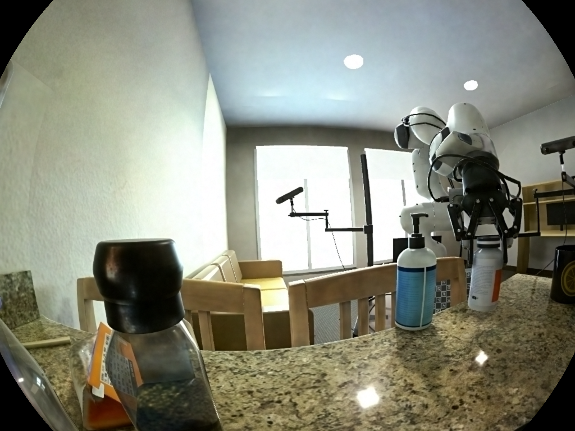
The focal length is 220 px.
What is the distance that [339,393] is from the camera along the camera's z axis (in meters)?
0.17

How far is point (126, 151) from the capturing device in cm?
65.9

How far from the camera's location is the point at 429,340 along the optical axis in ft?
0.77

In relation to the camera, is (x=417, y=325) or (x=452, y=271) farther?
(x=452, y=271)

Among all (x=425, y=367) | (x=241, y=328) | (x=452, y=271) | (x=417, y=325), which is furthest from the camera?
(x=241, y=328)

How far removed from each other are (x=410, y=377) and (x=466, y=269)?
0.62 m

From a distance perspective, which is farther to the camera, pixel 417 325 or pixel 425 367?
pixel 417 325

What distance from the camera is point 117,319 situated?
73 millimetres

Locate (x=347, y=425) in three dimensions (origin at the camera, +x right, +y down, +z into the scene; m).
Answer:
(0.052, 0.183, 0.124)

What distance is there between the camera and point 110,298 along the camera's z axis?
72mm

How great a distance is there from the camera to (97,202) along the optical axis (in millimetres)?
498

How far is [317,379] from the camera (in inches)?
7.92

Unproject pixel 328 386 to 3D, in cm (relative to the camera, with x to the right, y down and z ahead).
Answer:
(4.4, 18.6, 18.6)

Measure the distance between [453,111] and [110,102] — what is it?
984mm

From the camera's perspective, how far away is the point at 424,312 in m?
0.27

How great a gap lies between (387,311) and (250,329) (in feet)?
2.08

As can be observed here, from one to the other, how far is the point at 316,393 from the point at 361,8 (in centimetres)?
213.5
